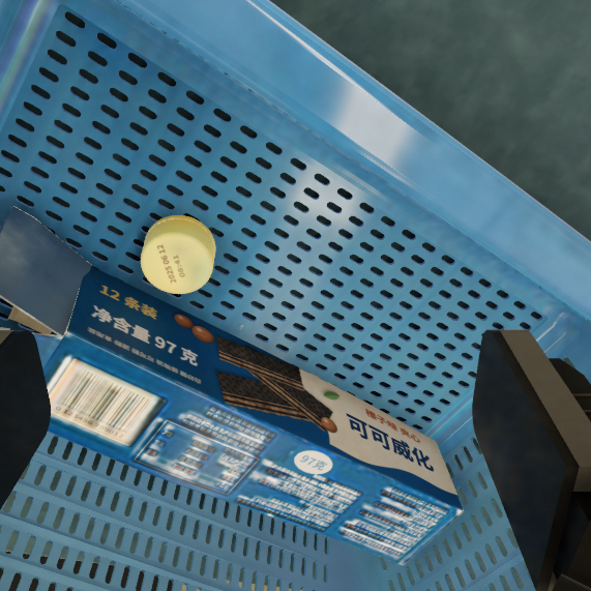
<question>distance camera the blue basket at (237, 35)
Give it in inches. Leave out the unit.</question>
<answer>5.0</answer>
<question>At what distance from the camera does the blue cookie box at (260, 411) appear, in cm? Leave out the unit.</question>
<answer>26.3</answer>
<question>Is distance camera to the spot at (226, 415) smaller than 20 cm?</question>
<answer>No.</answer>
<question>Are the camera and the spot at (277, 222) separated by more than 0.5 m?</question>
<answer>No.</answer>
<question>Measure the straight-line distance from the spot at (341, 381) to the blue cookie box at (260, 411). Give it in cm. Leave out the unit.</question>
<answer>6.6</answer>
